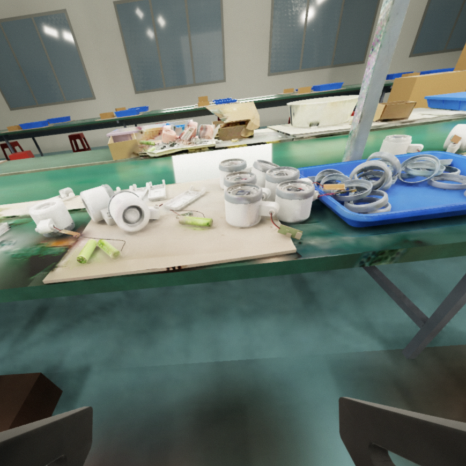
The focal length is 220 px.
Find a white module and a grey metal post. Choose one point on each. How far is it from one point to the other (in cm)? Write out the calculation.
White module: pixel (463, 133), depth: about 53.8 cm
Grey metal post: pixel (365, 118), depth: about 47.4 cm
Gap across the image: about 28.5 cm
Depth gap = 53.8 - 47.4 = 6.4 cm
Distance = sqrt(gap across the image^2 + depth gap^2) = sqrt(28.5^2 + 6.4^2) = 29.2 cm
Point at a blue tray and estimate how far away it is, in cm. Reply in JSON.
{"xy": [411, 205], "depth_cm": 36.6}
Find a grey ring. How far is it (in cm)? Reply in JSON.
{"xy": [459, 178], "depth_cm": 41.1}
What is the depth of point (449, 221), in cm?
32.5
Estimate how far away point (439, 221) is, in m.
0.33
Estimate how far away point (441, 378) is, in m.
0.79
